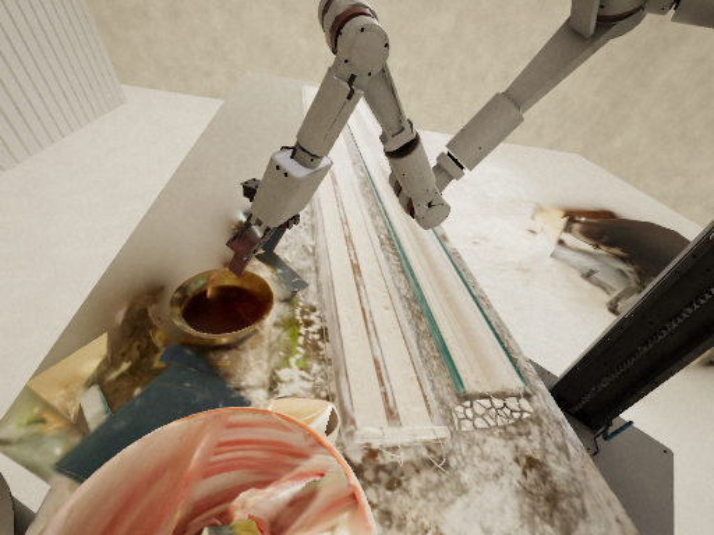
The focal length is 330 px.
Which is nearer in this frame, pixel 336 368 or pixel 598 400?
pixel 336 368

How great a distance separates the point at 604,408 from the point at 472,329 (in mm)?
504

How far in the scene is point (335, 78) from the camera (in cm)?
30.1

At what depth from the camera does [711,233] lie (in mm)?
572

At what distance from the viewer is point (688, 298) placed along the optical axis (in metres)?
0.656

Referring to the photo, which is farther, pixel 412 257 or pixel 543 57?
pixel 412 257

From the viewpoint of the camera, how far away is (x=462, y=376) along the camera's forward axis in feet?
1.906

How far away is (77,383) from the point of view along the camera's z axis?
1.477 feet

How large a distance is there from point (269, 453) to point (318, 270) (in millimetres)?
446

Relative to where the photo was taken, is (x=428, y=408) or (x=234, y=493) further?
(x=428, y=408)

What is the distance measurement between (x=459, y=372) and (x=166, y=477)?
459 millimetres

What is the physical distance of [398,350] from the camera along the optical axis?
1.945ft

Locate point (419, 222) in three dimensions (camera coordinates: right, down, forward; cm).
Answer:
(11.3, -8.2, 59.1)

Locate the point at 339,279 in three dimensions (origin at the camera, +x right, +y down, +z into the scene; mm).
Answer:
(-38, 26, 717)

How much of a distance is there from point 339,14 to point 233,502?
521 millimetres

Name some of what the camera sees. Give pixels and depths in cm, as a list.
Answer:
- brown round container (214, 309): 60.0 cm
- small white strip (96, 417): 43.1 cm
- cream molding (357, 347): 58.2 cm

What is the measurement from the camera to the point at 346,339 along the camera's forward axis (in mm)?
592

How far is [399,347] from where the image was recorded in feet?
1.963
